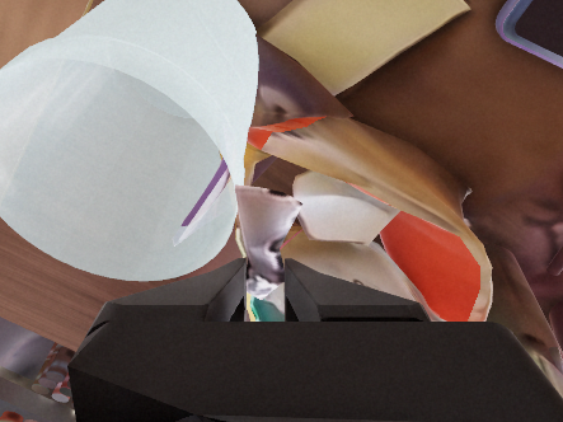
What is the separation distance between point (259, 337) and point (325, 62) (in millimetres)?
257

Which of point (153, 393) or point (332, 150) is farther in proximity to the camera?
point (332, 150)

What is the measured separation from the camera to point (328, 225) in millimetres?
289

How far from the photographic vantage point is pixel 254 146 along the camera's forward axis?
0.246 m

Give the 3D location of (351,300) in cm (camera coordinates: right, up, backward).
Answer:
(1.3, -1.6, -8.7)

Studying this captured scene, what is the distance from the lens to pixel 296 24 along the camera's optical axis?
0.291 m

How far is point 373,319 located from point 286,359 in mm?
16

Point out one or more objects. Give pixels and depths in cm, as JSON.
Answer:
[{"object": "crumpled foil wrapper", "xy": [259, 233], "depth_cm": 13.5}, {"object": "translucent plastic container", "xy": [151, 125], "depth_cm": 33.0}]

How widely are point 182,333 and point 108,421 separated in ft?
0.054

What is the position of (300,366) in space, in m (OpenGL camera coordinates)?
(0.003, -0.023, -0.071)

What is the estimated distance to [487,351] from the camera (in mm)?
72

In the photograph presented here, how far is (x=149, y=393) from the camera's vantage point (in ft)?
0.220

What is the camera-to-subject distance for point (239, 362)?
7.2 cm

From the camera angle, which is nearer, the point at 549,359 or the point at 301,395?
the point at 301,395

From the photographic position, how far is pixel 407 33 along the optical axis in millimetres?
288

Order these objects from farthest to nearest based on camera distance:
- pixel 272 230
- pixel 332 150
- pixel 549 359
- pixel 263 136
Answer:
pixel 549 359, pixel 332 150, pixel 263 136, pixel 272 230

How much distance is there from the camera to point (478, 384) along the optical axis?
0.066m
